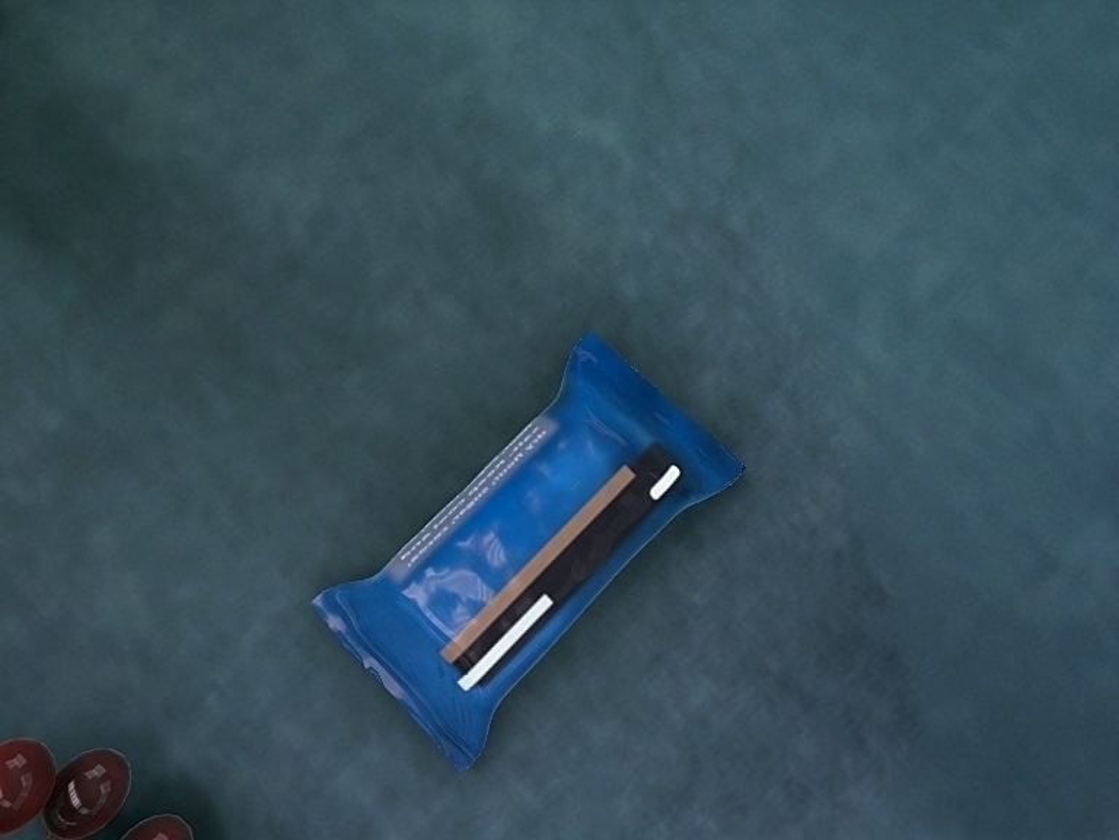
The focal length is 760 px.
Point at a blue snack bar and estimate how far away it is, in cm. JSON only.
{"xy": [458, 614], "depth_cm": 19.8}
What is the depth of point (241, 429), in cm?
24.3
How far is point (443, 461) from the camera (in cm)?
24.6
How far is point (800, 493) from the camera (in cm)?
25.3
